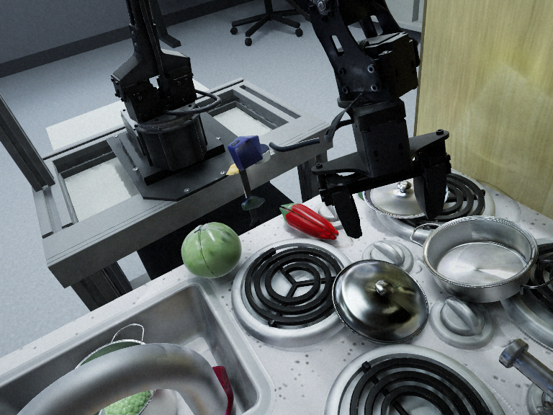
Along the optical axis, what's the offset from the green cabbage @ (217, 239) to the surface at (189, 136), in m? 0.125
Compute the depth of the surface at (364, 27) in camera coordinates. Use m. 0.266
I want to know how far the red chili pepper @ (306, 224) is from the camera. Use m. 0.451
